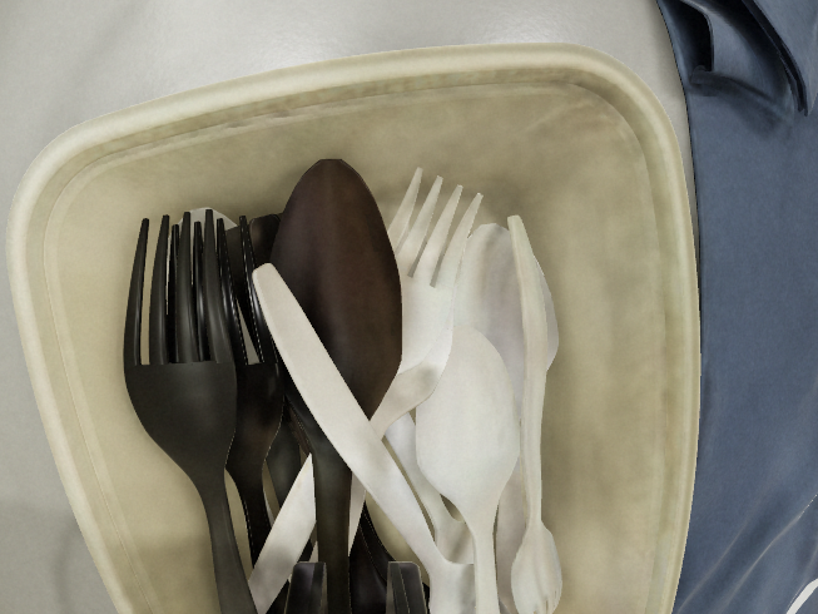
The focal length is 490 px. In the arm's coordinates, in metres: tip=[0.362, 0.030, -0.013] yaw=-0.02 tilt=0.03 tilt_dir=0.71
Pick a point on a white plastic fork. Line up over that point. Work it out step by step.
White plastic fork: at (424, 326)
Going straight down, the gripper lands at: (354, 536)
Gap right in the picture ≈ 0.018 m
Gap up in the picture ≈ 0.057 m
Picture right, in the arm's axes = (cos(yaw), sin(yaw)) = (cos(-0.02), sin(-0.02)) = (1.000, -0.020)
Picture up, in the arm's axes = (-sin(yaw), cos(yaw)) = (0.020, 1.000)
Move = gap right × picture right + gap up × picture up = 0.018 × (1.000, -0.020) + 0.057 × (0.020, 1.000) = (0.019, 0.057) m
New position = tip + move = (0.362, 0.030) + (0.019, 0.057) = (0.381, 0.087) m
Distance to move = √(0.019² + 0.057²) = 0.060 m
Already lined up (within 0.02 m)? 0.060 ≥ 0.02, so no
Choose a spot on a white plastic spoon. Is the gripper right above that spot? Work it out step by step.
White plastic spoon: at (480, 449)
Going straight down, the gripper lands at: (354, 536)
Gap right in the picture ≈ 0.035 m
Gap up in the picture ≈ 0.024 m
Picture right, in the arm's axes = (cos(yaw), sin(yaw)) = (cos(-0.02), sin(-0.02)) = (1.000, -0.020)
Picture up, in the arm's axes = (-sin(yaw), cos(yaw)) = (0.020, 1.000)
Move = gap right × picture right + gap up × picture up = 0.035 × (1.000, -0.020) + 0.024 × (0.020, 1.000) = (0.035, 0.023) m
New position = tip + move = (0.362, 0.030) + (0.035, 0.023) = (0.397, 0.053) m
Distance to move = √(0.035² + 0.023²) = 0.042 m
Lined up (within 0.02 m)? 0.042 ≥ 0.02, so no
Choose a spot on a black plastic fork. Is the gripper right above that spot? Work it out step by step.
Black plastic fork: at (194, 396)
Going straight down, the gripper lands at: (354, 536)
Gap right in the picture ≈ -0.036 m
Gap up in the picture ≈ 0.044 m
Picture right, in the arm's axes = (cos(yaw), sin(yaw)) = (cos(-0.02), sin(-0.02)) = (1.000, -0.020)
Picture up, in the arm's axes = (-sin(yaw), cos(yaw)) = (0.020, 1.000)
Move = gap right × picture right + gap up × picture up = -0.036 × (1.000, -0.020) + 0.044 × (0.020, 1.000) = (-0.035, 0.045) m
New position = tip + move = (0.362, 0.030) + (-0.035, 0.045) = (0.327, 0.075) m
Distance to move = √((-0.035)² + 0.045²) = 0.057 m
Lined up (within 0.02 m)? 0.057 ≥ 0.02, so no
